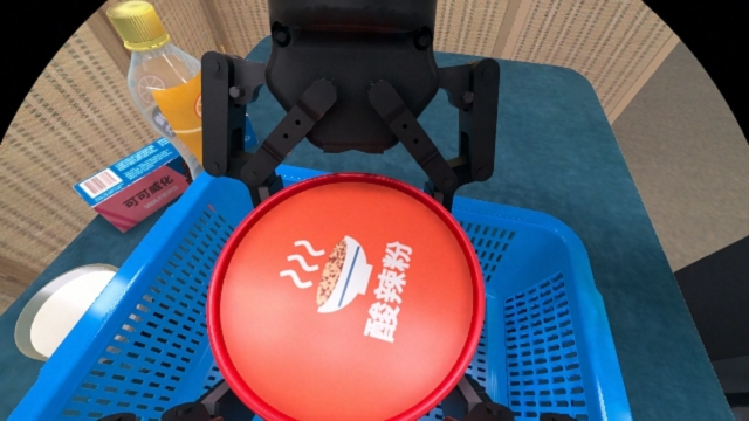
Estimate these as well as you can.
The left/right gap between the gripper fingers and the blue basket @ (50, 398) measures 18.0 centimetres left.
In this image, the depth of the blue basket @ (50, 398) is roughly 17.3 centimetres.
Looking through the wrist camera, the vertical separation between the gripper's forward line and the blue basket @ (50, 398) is 2.4 centimetres down.
